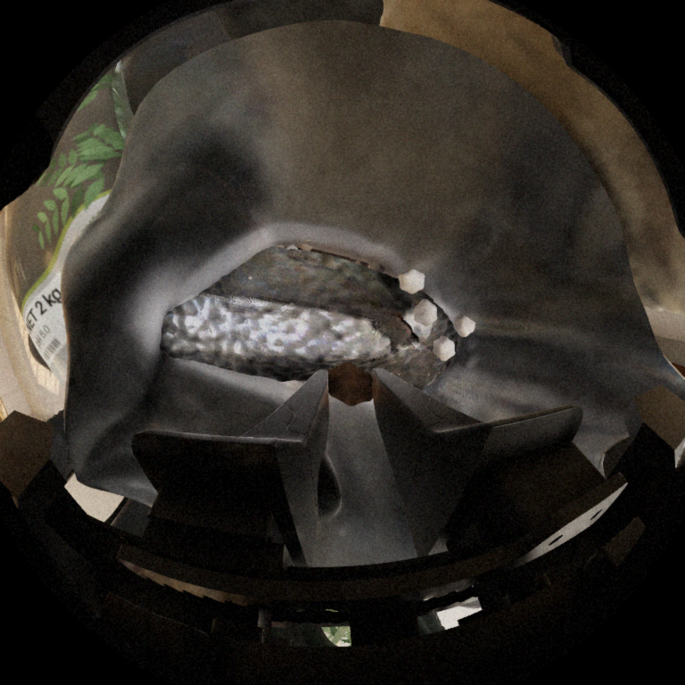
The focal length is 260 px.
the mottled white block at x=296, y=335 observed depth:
127 mm
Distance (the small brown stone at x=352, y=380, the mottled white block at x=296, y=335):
40 mm
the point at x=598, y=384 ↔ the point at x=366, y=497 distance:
118 mm
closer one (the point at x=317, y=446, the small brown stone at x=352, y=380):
the point at x=317, y=446
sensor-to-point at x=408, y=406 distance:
71 mm
